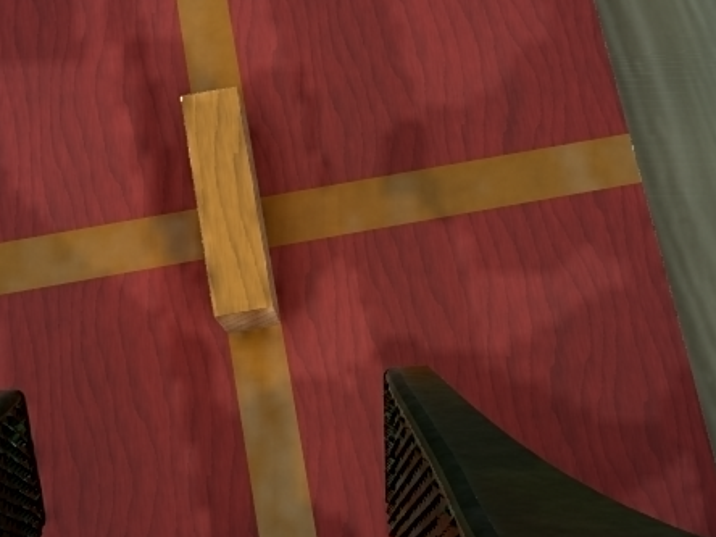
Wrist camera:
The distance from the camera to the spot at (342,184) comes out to 9.7 inches.
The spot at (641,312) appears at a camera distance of 9.4 inches.
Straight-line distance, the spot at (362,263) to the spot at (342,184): 0.9 inches.
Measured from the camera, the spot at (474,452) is 3.5 inches away.
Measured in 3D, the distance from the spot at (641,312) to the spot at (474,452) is 6.4 inches.
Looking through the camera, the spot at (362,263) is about 9.5 inches away.
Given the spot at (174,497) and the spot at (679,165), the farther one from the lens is the spot at (679,165).
